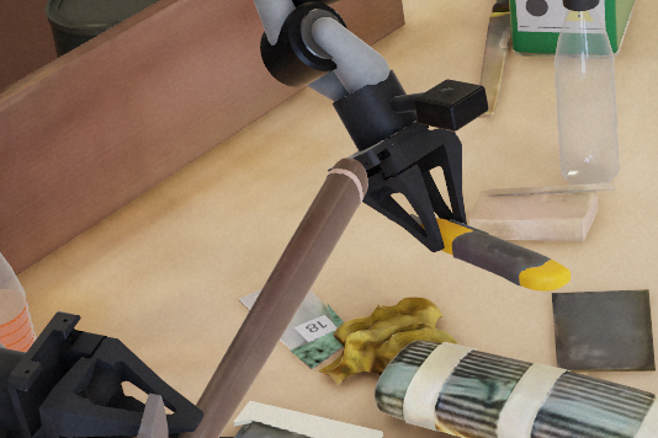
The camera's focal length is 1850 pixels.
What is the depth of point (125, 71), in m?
1.77
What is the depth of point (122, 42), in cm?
176.0
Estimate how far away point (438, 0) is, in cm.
210.5
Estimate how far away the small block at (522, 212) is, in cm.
167.4
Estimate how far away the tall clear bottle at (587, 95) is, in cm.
169.1
